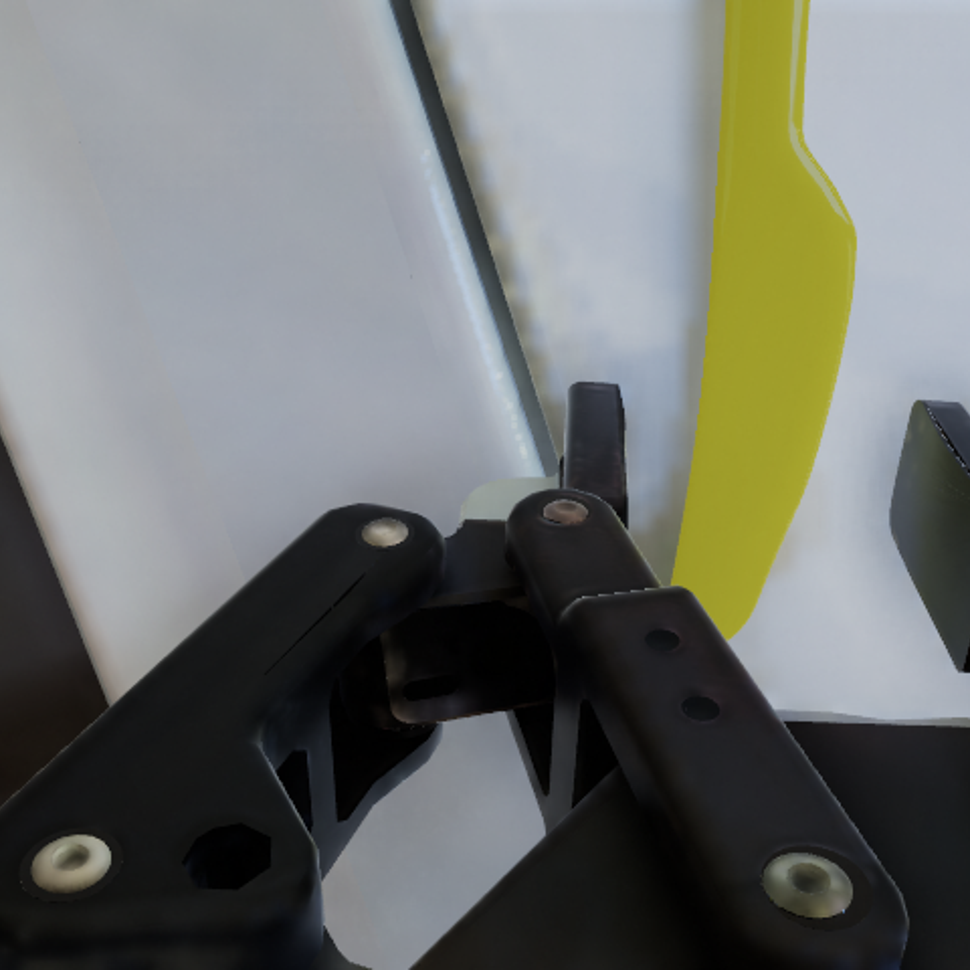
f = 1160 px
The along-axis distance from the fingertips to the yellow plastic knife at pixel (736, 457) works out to 0.4 in.
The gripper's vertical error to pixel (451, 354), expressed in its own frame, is 0.2 in up.
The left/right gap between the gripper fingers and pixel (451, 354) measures 1.8 in to the left.
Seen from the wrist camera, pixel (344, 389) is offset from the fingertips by 2.5 in to the left.
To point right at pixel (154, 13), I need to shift 3.6 in to the left and 2.2 in up.
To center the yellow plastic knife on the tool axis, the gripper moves 0.1 in to the left and 0.3 in down.
